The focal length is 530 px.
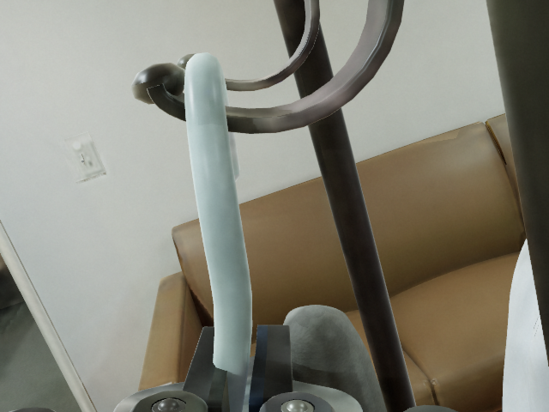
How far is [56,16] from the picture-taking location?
5.741 feet

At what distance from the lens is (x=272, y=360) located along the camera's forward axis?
0.104m

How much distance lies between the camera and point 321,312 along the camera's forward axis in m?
0.351

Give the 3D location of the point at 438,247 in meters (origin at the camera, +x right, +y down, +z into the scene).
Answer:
(0.565, 0.143, 1.836)

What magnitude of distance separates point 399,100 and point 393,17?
1945 mm

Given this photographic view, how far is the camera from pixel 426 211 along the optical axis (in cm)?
183.4

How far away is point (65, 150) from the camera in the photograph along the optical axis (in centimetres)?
186.3

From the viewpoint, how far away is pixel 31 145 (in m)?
1.852

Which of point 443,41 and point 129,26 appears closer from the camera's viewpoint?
point 129,26

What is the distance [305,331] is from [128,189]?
5.535 ft

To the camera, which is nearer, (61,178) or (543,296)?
(543,296)

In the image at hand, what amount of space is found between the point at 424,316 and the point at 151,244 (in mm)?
1010

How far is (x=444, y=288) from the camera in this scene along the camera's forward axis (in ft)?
5.680

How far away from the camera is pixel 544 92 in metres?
0.051

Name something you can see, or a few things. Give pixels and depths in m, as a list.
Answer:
- clothes rack (311, 89): 0.261 m

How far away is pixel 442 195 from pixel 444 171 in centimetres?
8.8

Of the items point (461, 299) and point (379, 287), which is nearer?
point (379, 287)

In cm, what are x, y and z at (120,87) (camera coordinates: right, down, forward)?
(-53.0, -40.6, 183.4)
